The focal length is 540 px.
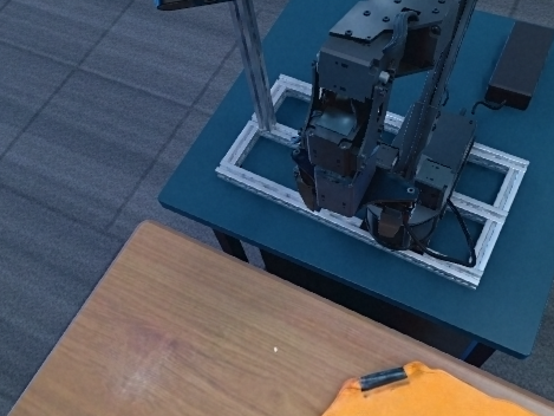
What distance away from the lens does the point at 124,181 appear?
169.2 centimetres

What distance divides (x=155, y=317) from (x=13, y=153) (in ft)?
4.584

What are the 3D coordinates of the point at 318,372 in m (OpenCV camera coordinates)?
(0.046, 0.183, 0.599)

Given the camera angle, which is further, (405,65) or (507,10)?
(507,10)

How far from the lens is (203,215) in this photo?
75.9cm

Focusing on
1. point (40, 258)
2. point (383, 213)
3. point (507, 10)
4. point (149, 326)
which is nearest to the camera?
point (383, 213)

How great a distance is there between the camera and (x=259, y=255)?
1.513m

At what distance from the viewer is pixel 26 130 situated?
1.844 m

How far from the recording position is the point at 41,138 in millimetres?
1818

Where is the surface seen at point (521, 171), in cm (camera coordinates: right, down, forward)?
(32.1, -4.7, 70.4)

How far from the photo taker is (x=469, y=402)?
1.845 ft

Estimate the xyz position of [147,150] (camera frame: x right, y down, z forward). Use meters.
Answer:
(-0.418, -0.184, 1.740)

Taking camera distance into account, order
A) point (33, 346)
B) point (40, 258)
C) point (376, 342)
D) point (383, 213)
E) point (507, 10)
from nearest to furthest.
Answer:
point (383, 213)
point (376, 342)
point (33, 346)
point (40, 258)
point (507, 10)

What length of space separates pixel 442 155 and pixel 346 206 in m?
0.349

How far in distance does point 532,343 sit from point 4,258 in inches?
58.46

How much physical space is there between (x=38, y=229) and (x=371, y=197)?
58.55 inches

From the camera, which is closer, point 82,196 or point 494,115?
point 494,115

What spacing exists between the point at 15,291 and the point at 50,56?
3.035ft

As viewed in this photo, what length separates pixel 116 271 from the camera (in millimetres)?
690

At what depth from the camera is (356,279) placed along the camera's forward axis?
0.686 metres

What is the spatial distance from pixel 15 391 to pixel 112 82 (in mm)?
1050

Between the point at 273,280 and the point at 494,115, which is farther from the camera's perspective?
the point at 494,115

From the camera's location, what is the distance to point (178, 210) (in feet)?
2.544
